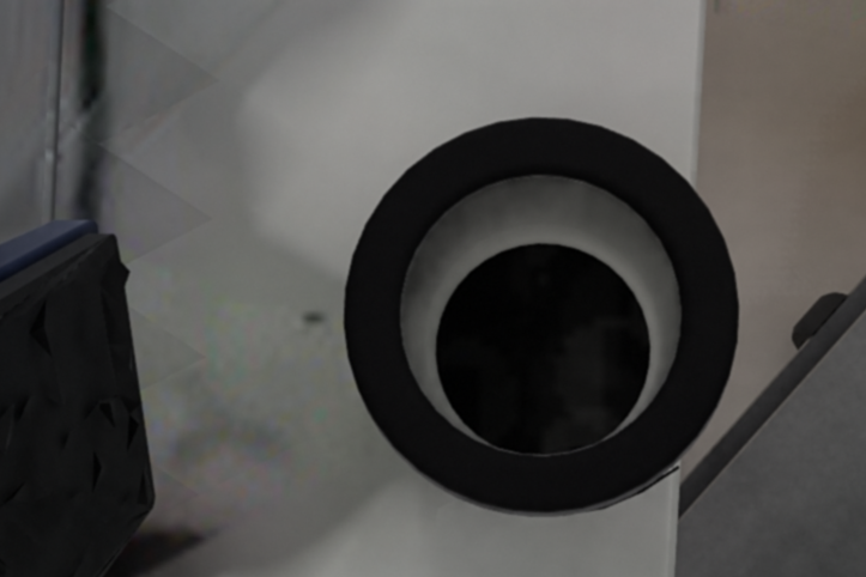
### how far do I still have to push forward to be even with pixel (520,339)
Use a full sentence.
Ignoring sideways offset, pixel (520,339) is ahead of the fingertips along the gripper's axis by 9.3 cm.

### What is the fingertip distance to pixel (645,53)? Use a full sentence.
The distance separating pixel (645,53) from the fingertips is 11.4 cm.

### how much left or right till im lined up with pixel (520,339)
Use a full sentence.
To line the gripper up with pixel (520,339), it needs to move 0.4 cm to the left.

